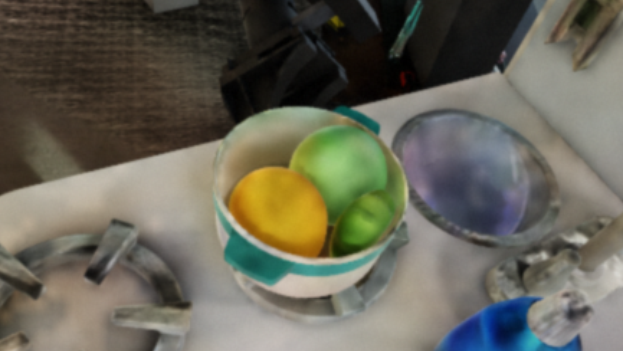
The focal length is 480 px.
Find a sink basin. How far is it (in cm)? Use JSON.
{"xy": [482, 203], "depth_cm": 51.3}
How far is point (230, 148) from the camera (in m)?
0.32
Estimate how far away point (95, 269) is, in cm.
30.5
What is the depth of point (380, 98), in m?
1.03
